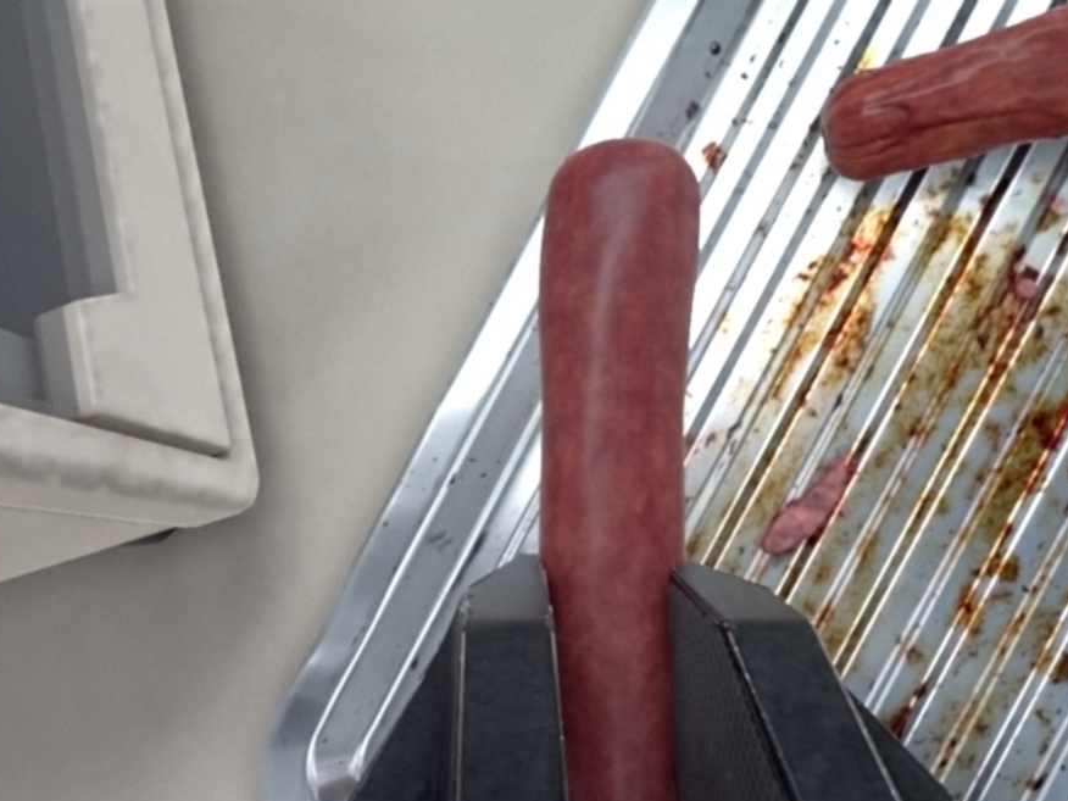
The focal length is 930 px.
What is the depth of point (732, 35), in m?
0.160
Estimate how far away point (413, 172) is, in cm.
17.8
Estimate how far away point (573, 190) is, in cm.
9.9
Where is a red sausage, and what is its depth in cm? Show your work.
Location: (868, 118)
Edges: (969, 39), (997, 149)
Apparent size = √((997 − 969)² + (149 − 39)²) = 114 px
True size ≈ 1.7 cm
Depth = focal length × true size ÷ apparent size = 930 × 1.7 ÷ 114 = 13.9 cm
